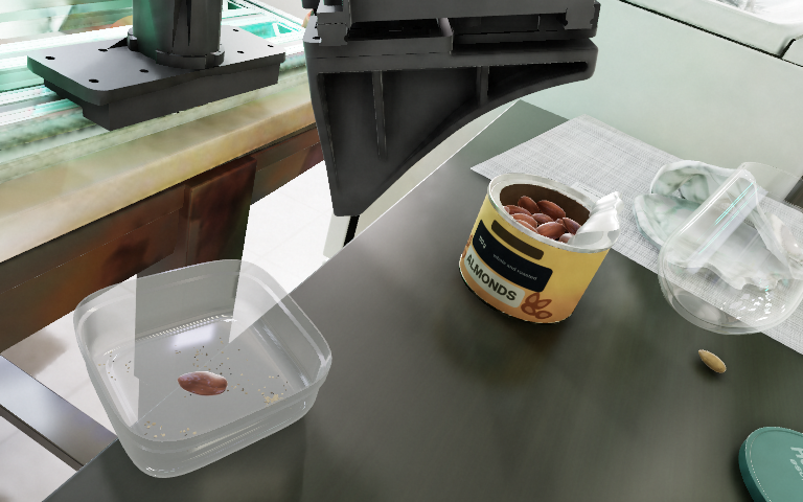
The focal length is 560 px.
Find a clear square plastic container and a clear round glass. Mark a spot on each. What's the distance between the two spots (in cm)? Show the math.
Clear square plastic container: pixel (223, 304), depth ≈ 29.0 cm
Clear round glass: pixel (746, 235), depth ≈ 34.8 cm
Gap in the image plane ≈ 31.0 cm
Depth gap = 34.8 - 29.0 = 5.8 cm
Straight-line distance = sqrt(gap in the image plane^2 + depth gap^2) = sqrt(31.0^2 + 5.8^2) = 31.5 cm
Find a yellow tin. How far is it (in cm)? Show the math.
Position in the image: (551, 271)
Edges: (475, 220), (597, 268)
Apparent span = sqrt((597 - 475)^2 + (268 - 220)^2) = 131 px
Physical span ≈ 8.0 cm
Distance from the camera = focal length * physical span / apparent span = 560 * 8.0 / 131 = 34.2 cm
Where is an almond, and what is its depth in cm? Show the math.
Position in the image: (198, 382)
Edges: (179, 383), (227, 383)
Apparent span = 227 - 179 = 48 px
Physical span ≈ 2.0 cm
Distance from the camera = focal length * physical span / apparent span = 560 * 2.0 / 48 = 23.3 cm
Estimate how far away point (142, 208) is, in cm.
44.1
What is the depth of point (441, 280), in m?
0.367
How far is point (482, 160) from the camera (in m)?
0.543
